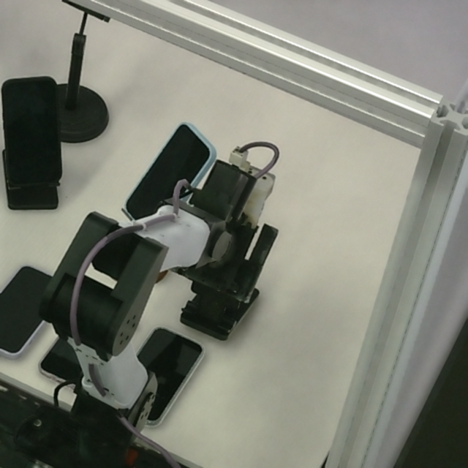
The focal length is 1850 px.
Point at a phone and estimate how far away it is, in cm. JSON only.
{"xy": [39, 102], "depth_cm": 247.7}
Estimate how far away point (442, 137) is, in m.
1.38
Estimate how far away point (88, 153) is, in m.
2.64
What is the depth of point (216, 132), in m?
2.71
